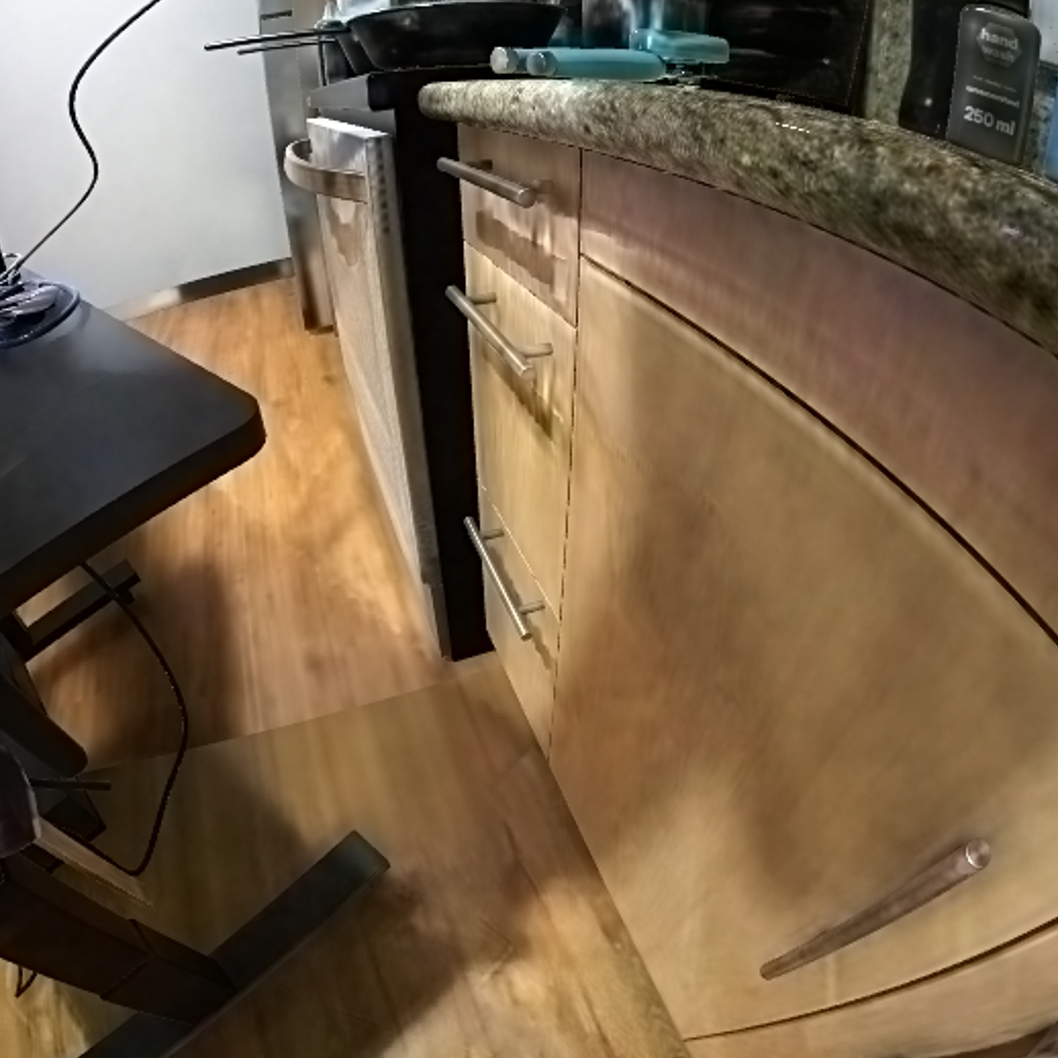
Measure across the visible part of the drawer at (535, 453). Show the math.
True size ≈ 29.9 cm
Endpoints: (505, 271), (561, 603)
Size in pixels = √((561 - 505)² + (603 - 271)²) = 337 px
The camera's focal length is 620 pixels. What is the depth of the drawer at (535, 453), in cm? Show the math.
Depth = focal length · true size / size in pixels = 620 · 29.9 / 337 = 55.0 cm
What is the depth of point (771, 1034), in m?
0.323
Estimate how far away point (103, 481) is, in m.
0.209
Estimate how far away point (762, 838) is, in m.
0.311
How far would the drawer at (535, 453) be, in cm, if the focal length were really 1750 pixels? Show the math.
Depth = focal length · true size / size in pixels = 1750 · 29.9 / 337 = 155.3 cm
